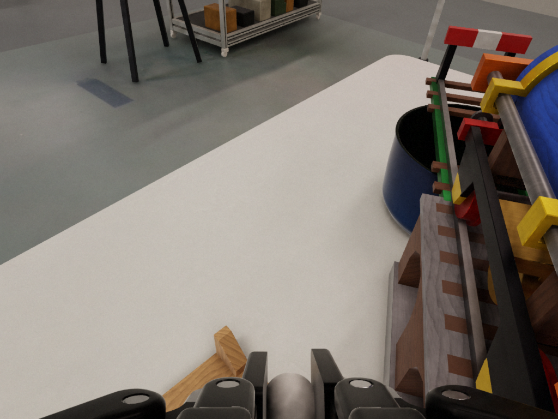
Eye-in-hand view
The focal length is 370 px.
Is the straps at column 523, row 89 on the gripper's right or left side?
=> right
Approach-axis distance from fingertips to the straps at column 523, row 89, please. Answer in cm.
=> 5.5cm
Does the robot need to move its hand up or down, as its camera sees things, to point at the straps at column 523, row 89?
=> up
